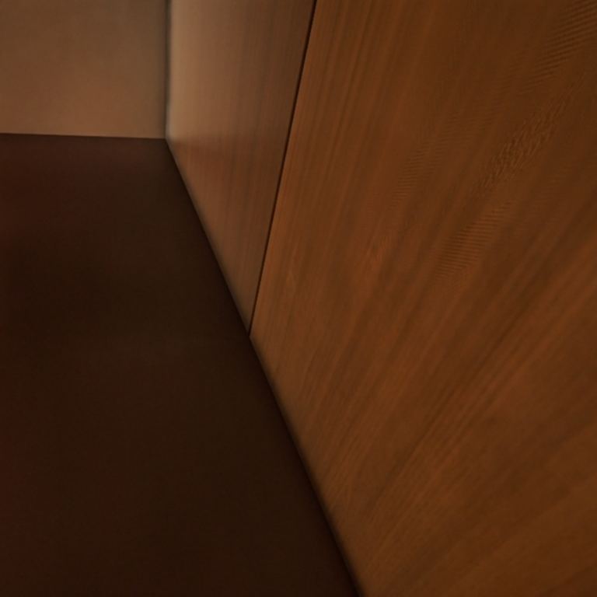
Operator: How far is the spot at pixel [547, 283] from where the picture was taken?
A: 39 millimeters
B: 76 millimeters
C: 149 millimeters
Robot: C: 149 millimeters
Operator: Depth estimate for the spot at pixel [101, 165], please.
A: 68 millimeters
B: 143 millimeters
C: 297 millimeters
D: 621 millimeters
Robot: D: 621 millimeters
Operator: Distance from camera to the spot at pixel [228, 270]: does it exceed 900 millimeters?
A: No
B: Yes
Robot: A: No
